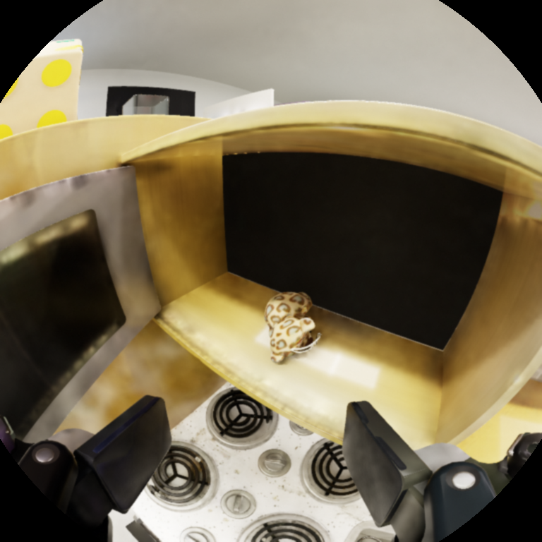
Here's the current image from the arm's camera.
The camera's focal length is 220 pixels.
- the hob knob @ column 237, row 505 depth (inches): 7.0
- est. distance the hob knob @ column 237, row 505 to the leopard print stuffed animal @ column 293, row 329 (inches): 11.4
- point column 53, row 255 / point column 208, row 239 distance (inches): 7.7
